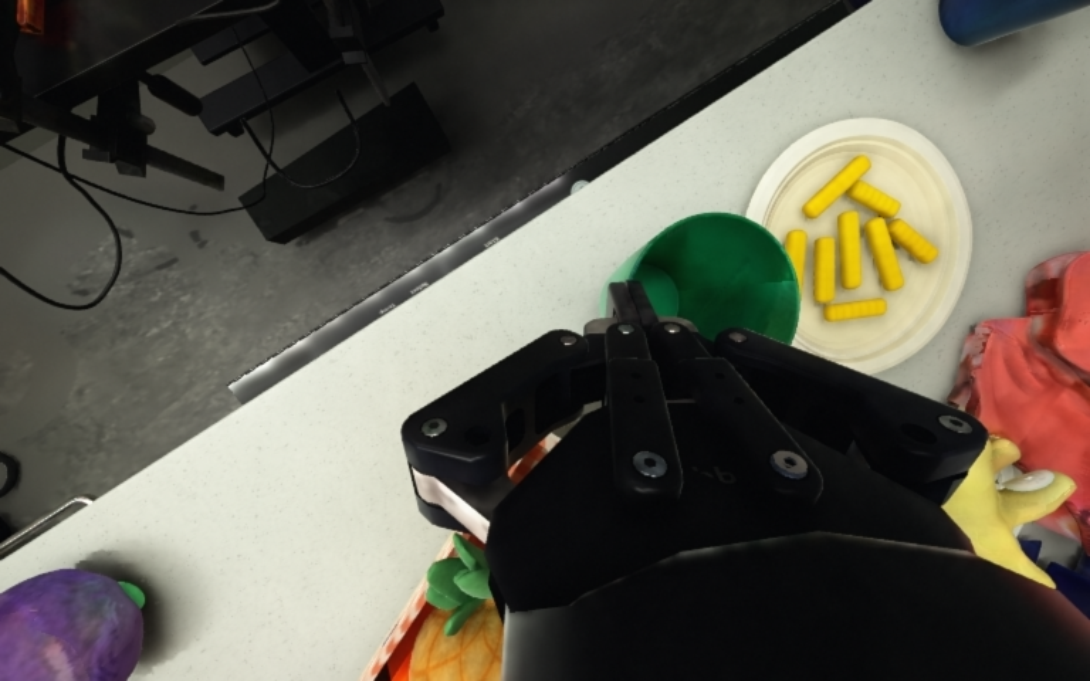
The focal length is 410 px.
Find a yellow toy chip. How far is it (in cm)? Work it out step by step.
Pixel: (910, 236)
Endpoints: (888, 222), (933, 260)
Apparent size = sqrt((933 - 888)**2 + (260 - 222)**2) = 59 px
True size ~ 4.3 cm
Distance = focal length * true size / apparent size = 410 * 4.3 / 59 = 29.9 cm
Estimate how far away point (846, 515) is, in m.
0.070
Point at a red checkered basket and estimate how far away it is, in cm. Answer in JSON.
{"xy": [420, 600], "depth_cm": 19.0}
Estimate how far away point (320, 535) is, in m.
0.276
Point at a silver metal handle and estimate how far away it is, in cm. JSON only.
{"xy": [70, 505], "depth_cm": 35.7}
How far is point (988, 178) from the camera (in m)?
0.307
